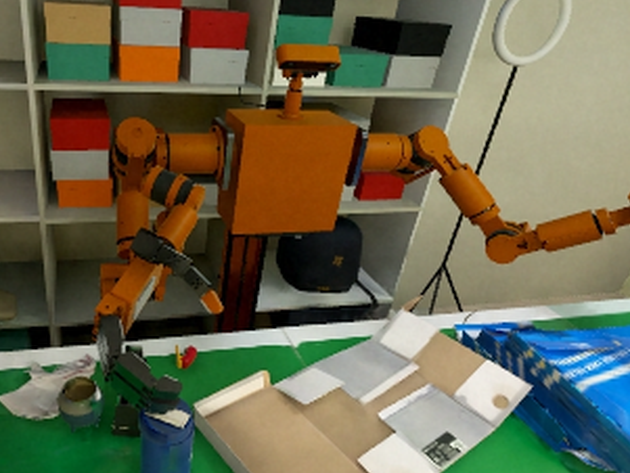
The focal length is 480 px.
Give me the direct distance from the unfolded cardboard box near (335, 461) to the round footed cup near (84, 407).
1: 2.4 ft
2: 1.5 ft
=> 2
Give me the direct distance from the point at (137, 155) to the point at (381, 252).
1: 1.3 ft
2: 3.3 ft
3: 2.1 ft
4: 5.2 ft
=> 4
Give me the direct distance from the point at (212, 114) to the point at (465, 178).
1: 1.3 ft
2: 3.8 ft
3: 2.2 ft
4: 0.8 ft
=> 2
Give me the direct distance from the point at (181, 120) to the point at (409, 187).
1: 3.4 ft
2: 7.4 ft
3: 11.1 ft
4: 5.0 ft
=> 1
For this image, determine the depth of the point at (381, 252).
1: 2.6 ft
2: 5.5 ft
3: 8.0 ft
4: 3.8 ft
=> 3
Estimate the distance from the camera to the unfolded cardboard box near (335, 461).
1: 2.9 ft
2: 5.0 ft
=> 1
At what distance from the camera does the round footed cup near (84, 407) appear?
1: 1.2 ft
2: 0.6 ft
3: 2.5 ft
=> 3
